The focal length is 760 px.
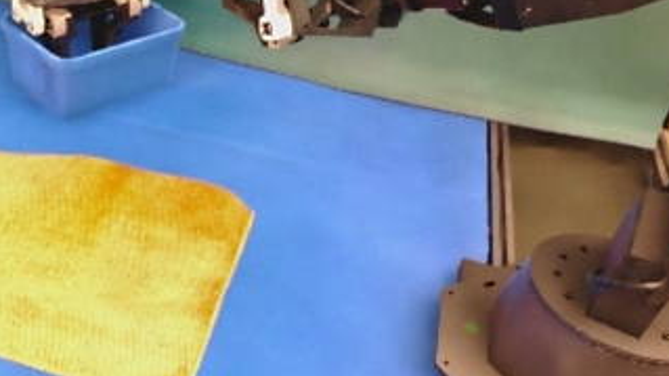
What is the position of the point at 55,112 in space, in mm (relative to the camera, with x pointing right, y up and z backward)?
(-292, 81, -767)

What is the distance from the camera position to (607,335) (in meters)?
0.53

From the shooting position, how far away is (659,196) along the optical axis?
574mm

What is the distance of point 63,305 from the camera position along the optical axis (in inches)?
22.55

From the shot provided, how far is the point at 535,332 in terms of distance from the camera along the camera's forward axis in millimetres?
557

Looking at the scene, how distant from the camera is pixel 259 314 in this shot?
2.021 feet

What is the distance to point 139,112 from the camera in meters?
0.81

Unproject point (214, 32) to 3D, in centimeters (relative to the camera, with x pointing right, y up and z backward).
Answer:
(-14.6, 18.7, -92.4)

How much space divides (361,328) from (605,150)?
0.47 metres

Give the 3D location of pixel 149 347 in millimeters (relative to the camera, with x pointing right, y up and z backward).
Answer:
(-140, -122, -562)

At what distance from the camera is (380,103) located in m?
0.91

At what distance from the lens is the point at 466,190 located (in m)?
0.80

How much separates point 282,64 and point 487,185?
27.4 cm

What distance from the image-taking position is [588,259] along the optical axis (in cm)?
59.7
